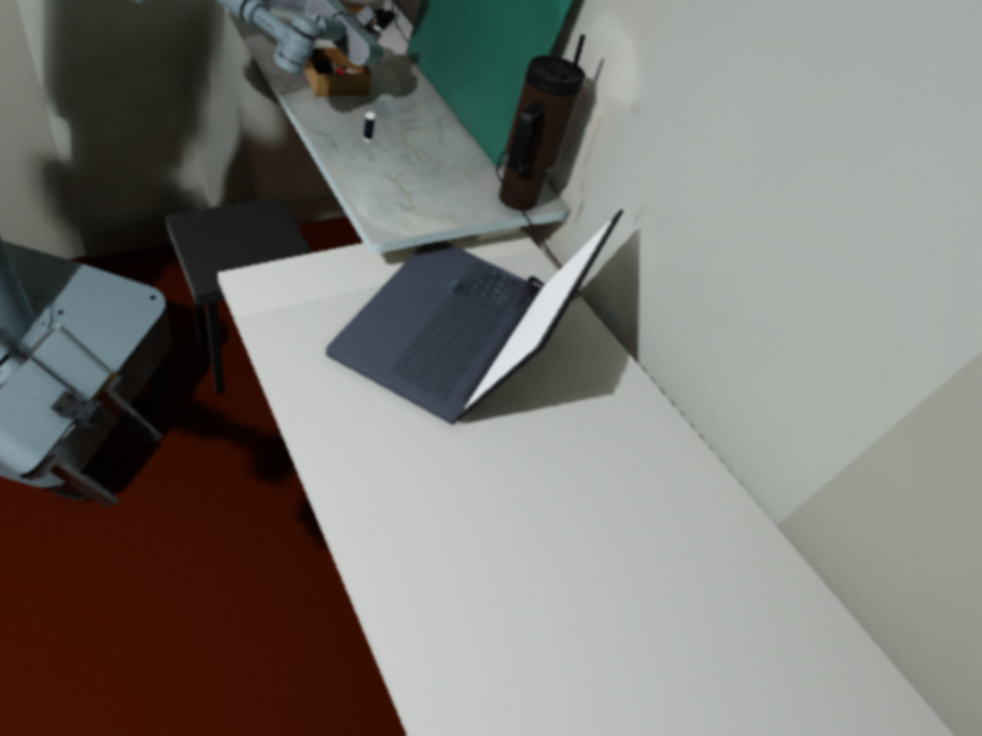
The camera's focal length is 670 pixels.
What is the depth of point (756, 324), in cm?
98.8
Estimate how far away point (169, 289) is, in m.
2.13
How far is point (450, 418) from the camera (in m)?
1.02
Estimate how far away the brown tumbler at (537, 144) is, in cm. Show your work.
Actual span: about 9.8 cm
Endpoints: (508, 135), (560, 151)
Span in pixels = sqrt((560 - 508)^2 + (151 - 135)^2) = 54 px
Depth = focal length * actual span / span in pixels = 670 * 9.8 / 54 = 121.6 cm
